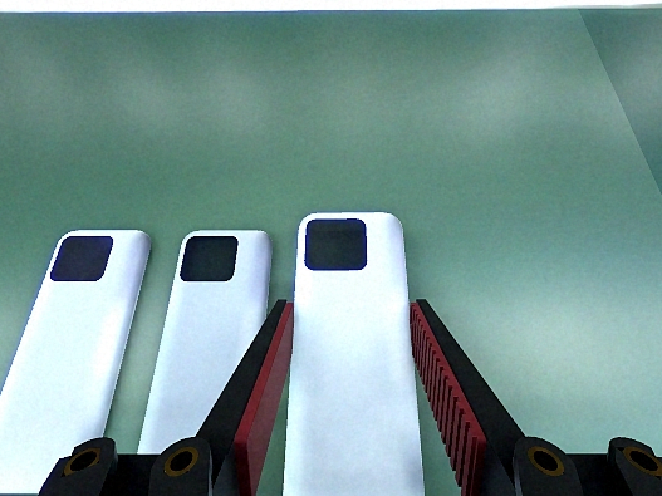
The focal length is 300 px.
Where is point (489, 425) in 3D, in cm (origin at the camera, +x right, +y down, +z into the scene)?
(3.9, 4.3, 7.5)

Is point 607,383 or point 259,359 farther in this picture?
point 607,383

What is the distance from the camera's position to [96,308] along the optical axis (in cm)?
17.4

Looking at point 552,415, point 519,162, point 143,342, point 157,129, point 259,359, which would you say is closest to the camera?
point 259,359

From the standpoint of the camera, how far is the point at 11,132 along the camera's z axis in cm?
22.4

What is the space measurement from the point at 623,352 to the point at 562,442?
2.38 inches

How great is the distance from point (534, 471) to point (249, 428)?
0.203 feet

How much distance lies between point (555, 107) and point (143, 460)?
0.295m

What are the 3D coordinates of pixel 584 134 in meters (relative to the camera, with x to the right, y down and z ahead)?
(0.183, -0.082, 0.203)

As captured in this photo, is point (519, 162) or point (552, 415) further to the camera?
point (519, 162)

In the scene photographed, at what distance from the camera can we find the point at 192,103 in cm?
22.6

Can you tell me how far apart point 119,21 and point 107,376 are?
29.0cm

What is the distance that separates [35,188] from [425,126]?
0.271m

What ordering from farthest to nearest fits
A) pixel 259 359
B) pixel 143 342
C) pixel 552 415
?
pixel 143 342, pixel 552 415, pixel 259 359

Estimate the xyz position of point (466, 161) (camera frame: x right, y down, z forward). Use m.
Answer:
(0.095, -0.061, 0.200)

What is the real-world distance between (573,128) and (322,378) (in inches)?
9.49

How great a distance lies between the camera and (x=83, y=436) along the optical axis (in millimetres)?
155

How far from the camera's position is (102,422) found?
0.159 meters

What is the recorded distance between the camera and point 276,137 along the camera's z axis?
213 mm

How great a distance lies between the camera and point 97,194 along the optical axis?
0.671 feet

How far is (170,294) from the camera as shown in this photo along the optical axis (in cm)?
18.1

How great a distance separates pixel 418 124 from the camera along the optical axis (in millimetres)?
212

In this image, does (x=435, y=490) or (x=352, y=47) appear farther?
(x=352, y=47)
